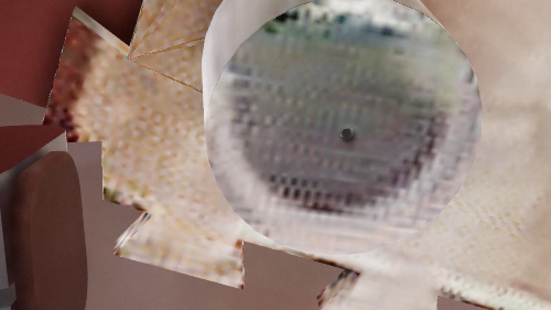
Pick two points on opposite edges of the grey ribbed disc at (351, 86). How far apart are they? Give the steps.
True size ≈ 6.6 cm
Endpoints: (225, 199), (432, 14)
Size in the image = √((432 − 225)² + (199 − 14)²) = 278 px
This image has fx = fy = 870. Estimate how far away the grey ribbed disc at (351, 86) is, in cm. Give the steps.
Distance = focal length × true size / size in the image = 870 × 6.6 / 278 = 20.7 cm
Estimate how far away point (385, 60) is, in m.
0.201
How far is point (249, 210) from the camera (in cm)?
21.1
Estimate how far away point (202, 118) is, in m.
0.254
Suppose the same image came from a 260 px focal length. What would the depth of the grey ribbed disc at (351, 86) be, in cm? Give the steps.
Distance = focal length × true size / size in the image = 260 × 6.6 / 278 = 6.2 cm
